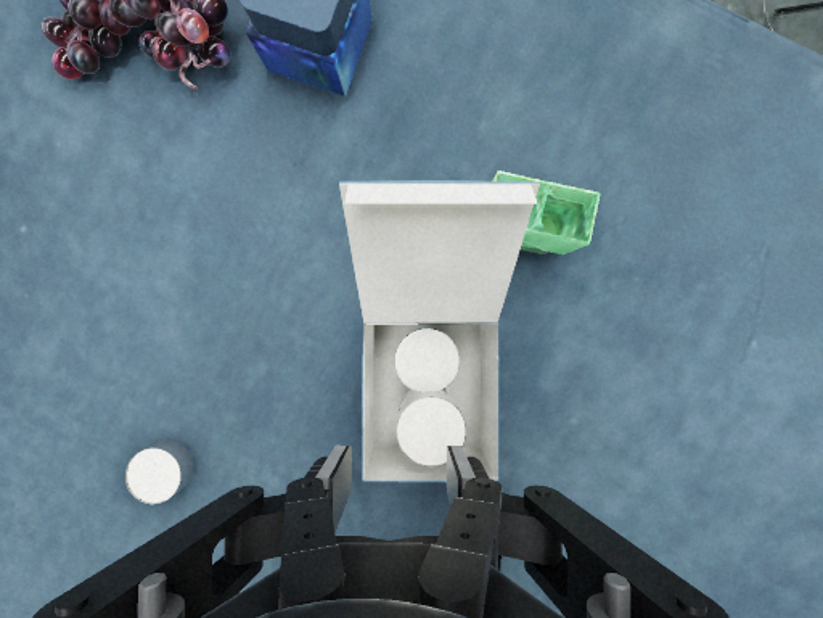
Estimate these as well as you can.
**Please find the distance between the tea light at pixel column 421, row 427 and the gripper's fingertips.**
38 mm

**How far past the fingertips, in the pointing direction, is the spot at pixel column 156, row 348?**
102 mm

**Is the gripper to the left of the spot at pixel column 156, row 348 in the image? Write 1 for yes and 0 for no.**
0

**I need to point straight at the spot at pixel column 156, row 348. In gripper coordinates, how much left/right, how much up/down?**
left by 181 mm and up by 46 mm

